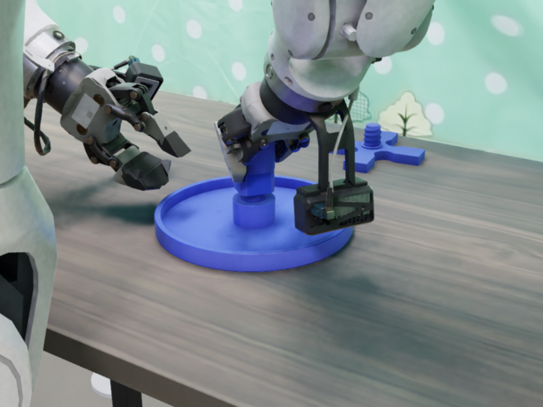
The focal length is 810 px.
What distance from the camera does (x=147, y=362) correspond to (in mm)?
614

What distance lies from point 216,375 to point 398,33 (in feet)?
0.910

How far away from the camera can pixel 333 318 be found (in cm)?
67.0

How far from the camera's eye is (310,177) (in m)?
0.962

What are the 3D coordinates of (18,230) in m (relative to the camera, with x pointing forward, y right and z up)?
(0.488, -0.151, -0.016)

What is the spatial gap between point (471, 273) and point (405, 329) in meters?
0.121

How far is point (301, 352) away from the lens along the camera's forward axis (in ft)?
2.048

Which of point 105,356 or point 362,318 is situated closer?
point 105,356

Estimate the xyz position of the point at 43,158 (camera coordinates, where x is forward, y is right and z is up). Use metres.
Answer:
(1.024, -0.285, 0.056)

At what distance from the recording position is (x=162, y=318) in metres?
0.672

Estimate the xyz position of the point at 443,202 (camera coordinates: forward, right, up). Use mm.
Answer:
(891, 189, 1)

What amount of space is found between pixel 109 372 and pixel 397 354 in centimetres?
22.3

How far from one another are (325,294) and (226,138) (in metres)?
0.164

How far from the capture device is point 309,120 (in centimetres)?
67.5

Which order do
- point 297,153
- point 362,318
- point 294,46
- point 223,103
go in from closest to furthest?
point 294,46 → point 362,318 → point 297,153 → point 223,103

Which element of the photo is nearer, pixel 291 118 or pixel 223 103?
pixel 291 118

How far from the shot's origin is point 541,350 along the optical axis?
2.048 feet

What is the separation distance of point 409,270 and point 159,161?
0.295 meters

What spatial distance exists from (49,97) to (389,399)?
0.464 m

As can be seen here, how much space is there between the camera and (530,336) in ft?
2.111

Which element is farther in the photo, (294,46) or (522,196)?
(522,196)

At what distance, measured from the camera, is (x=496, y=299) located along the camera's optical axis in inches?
27.39

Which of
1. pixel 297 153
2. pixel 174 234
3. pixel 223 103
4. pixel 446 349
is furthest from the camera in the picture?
pixel 223 103
